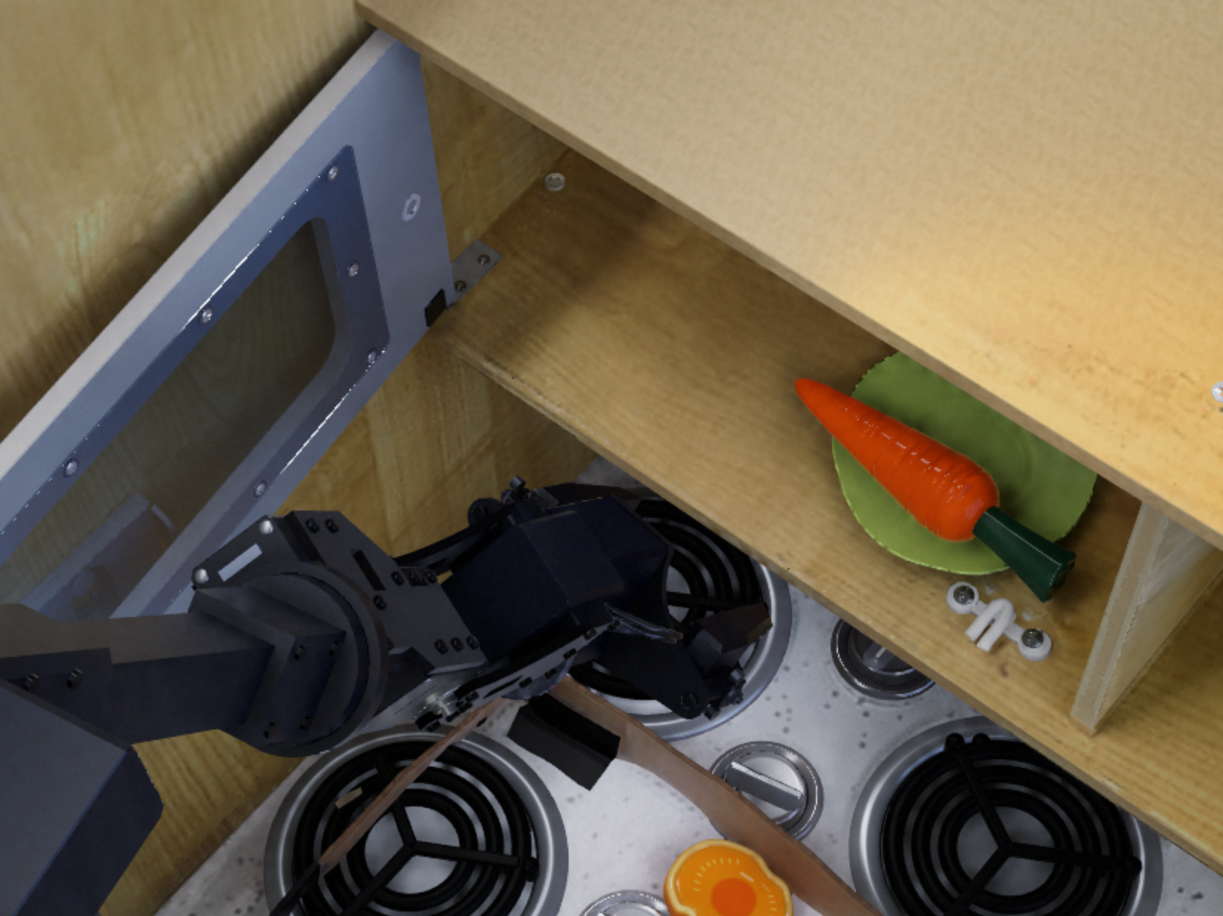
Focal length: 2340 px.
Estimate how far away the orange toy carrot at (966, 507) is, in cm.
87.8
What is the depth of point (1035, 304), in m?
0.695
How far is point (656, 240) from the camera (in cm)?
93.3
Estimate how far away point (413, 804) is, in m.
1.072
